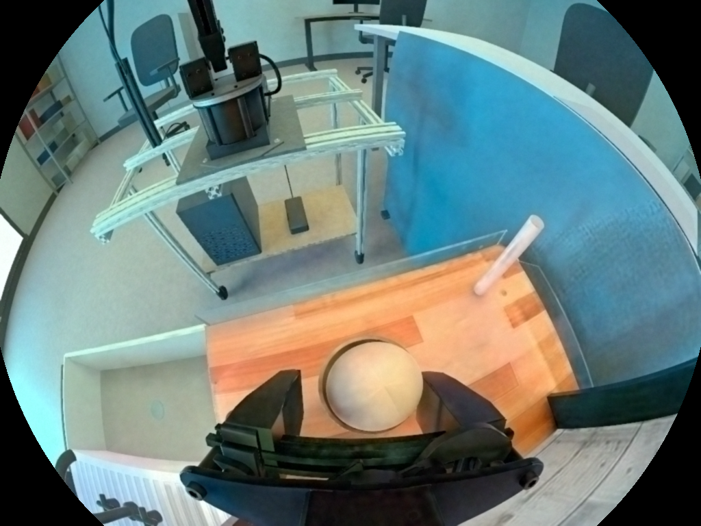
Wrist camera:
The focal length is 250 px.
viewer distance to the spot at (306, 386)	210 mm.
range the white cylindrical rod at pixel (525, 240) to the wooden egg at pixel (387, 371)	167 mm.
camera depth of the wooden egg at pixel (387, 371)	82 mm.
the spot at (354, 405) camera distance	78 mm.
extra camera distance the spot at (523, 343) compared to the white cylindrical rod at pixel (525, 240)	53 mm.
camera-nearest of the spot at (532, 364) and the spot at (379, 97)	The spot at (532, 364).
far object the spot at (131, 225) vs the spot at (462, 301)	The spot at (131, 225).
